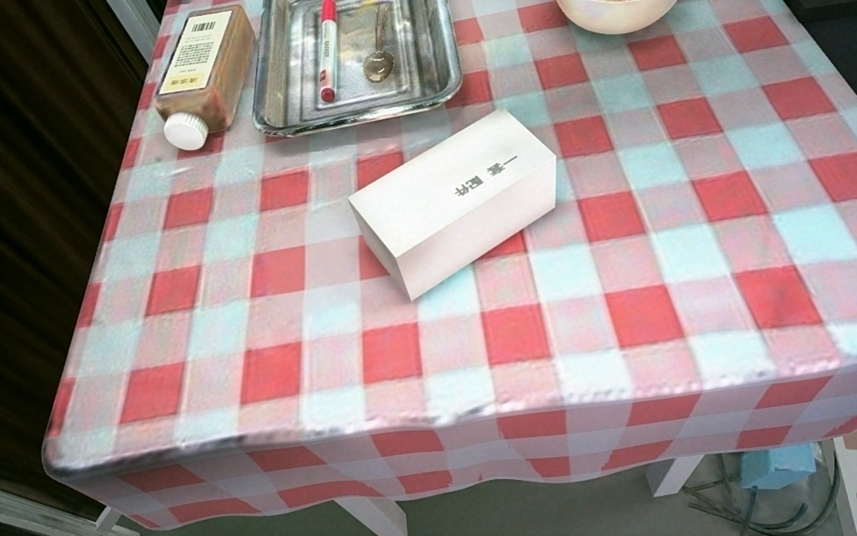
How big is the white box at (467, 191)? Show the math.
Actual span ~ 13.4 cm
Edges: (374, 253), (542, 143)
Span in pixels = sqrt((542 - 374)**2 + (253 - 143)**2) = 201 px
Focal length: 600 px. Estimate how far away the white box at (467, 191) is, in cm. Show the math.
Depth = focal length * actual span / span in pixels = 600 * 13.4 / 201 = 40.0 cm
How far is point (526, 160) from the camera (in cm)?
39.1
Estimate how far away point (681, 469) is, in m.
0.849
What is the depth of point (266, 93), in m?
0.527
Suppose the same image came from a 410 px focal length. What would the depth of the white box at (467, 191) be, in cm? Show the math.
Depth = focal length * actual span / span in pixels = 410 * 13.4 / 201 = 27.3 cm
